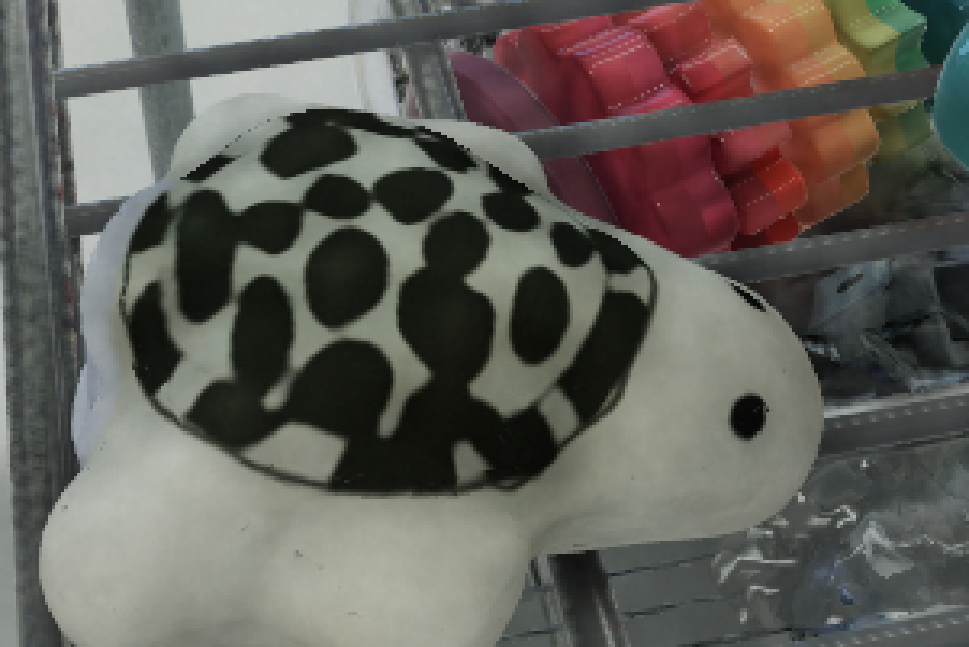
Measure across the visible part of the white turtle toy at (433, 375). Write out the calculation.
Physical span ~ 6.2 cm
Endpoints: (80, 375), (816, 375)
Span in the image = 816 - 80 = 736 px
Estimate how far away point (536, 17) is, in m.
0.197
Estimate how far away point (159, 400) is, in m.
0.134
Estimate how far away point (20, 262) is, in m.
0.166
